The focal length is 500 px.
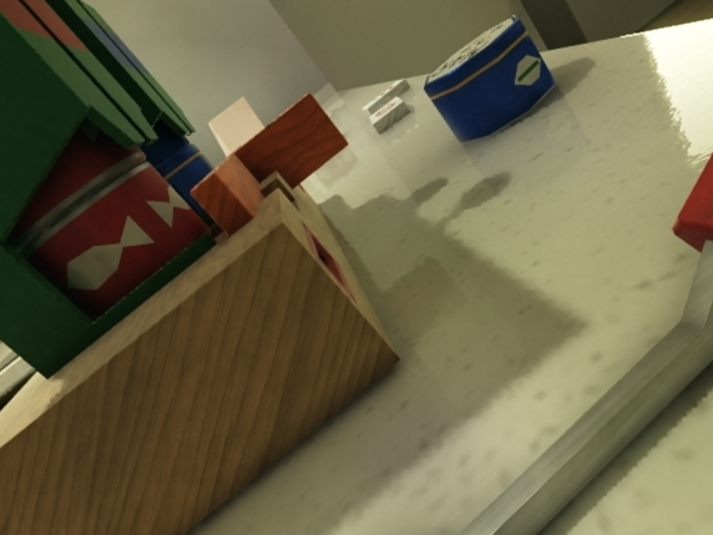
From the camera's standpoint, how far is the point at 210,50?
1.54 m

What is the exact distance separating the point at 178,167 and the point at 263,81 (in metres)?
1.45

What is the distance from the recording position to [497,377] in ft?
0.35

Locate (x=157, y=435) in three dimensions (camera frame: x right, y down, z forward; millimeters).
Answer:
(-49, 42, 129)

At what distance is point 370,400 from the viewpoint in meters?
0.13

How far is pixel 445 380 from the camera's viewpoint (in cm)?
11.8

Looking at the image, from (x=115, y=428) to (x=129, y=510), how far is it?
24 millimetres

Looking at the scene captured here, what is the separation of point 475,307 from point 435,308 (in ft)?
0.05

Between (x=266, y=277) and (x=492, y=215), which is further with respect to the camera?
(x=492, y=215)

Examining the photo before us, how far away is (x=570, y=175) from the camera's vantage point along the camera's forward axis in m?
0.15

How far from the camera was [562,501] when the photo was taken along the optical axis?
0.08 metres

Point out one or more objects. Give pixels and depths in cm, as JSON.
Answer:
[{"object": "orange wooden bar", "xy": [320, 141], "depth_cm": 23.2}]

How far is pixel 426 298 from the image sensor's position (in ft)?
0.51

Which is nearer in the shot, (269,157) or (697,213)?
(697,213)

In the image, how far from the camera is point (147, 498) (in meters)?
0.13

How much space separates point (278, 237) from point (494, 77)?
15.2 cm

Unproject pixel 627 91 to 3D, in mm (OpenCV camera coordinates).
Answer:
(99, -64, 175)

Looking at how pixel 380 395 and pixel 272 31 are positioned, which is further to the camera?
pixel 272 31
